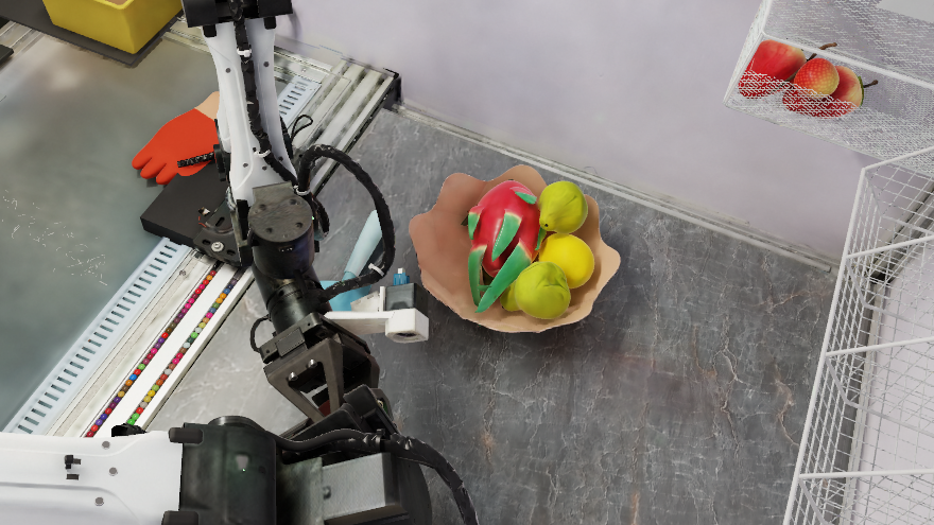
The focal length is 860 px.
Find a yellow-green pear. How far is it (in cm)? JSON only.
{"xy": [558, 198], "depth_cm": 103.3}
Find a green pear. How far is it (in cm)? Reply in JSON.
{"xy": [539, 295], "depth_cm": 97.0}
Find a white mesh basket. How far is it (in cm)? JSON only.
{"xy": [914, 6], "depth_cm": 86.1}
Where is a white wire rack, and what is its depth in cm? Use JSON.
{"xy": [809, 494], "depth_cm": 63.0}
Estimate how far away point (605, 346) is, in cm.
103.4
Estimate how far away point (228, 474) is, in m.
0.514
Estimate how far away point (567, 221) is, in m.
1.027
